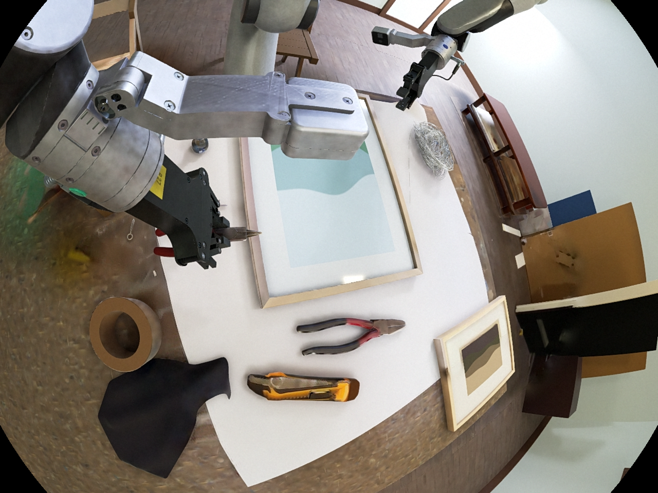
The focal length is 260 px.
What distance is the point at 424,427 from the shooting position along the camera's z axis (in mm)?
377

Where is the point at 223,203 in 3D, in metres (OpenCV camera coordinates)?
(-0.146, -0.060, 0.335)

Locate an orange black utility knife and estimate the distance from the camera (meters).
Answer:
(274, 391), 0.282 meters

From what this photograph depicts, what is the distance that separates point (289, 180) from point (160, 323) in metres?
0.27

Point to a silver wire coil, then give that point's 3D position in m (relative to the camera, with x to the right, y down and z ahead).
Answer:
[422, 148], at (0.205, -0.215, 0.513)

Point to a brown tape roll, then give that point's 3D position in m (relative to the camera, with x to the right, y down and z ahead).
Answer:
(101,346), at (-0.253, 0.111, 0.191)

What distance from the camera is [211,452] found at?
0.24 metres

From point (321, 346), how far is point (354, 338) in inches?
2.30

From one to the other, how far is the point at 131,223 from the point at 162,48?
1.67 meters

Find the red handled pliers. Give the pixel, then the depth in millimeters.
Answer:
(235, 236), 269 millimeters

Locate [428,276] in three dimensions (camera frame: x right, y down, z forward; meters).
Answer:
(0.184, 0.056, 0.450)

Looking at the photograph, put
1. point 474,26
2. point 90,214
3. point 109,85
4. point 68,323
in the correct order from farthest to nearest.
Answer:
point 474,26
point 90,214
point 68,323
point 109,85

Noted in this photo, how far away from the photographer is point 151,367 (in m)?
0.24

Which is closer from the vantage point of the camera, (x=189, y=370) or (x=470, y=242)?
(x=189, y=370)

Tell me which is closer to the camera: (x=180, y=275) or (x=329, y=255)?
(x=180, y=275)

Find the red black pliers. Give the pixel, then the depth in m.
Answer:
[381, 330], 0.371 m

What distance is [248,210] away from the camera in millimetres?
329

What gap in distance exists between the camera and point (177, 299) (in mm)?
283

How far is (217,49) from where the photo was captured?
3.962 feet

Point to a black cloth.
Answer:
[164,406]

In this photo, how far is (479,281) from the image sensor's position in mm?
513

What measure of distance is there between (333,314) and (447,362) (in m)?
0.24

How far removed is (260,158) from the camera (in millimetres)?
360
